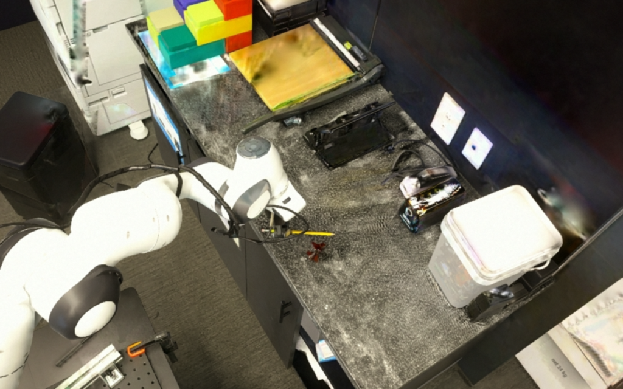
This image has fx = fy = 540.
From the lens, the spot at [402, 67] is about 5.5 feet away.
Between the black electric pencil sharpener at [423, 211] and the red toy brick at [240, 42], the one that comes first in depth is the black electric pencil sharpener.
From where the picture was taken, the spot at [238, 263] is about 6.6 feet away.
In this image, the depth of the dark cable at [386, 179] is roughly 5.0 feet.
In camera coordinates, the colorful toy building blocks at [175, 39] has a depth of 5.7 feet.
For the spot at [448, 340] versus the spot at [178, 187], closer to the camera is the spot at [178, 187].
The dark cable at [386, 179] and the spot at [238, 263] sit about 2.4 feet from each other.
